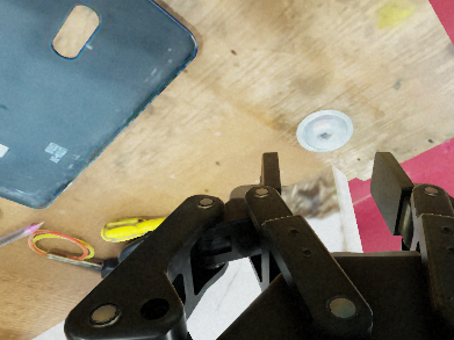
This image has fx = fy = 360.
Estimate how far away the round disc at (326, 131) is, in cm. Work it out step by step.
Physical size: about 3.1 cm
Edge pixels: (297, 131), (352, 131)
Size in the image = 352 - 297 = 55 px
Depth = focal length * physical size / size in the image = 360 * 3.1 / 55 = 20.3 cm
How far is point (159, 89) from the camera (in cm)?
16.4
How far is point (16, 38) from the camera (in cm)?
14.6
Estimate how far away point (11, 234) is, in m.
0.253
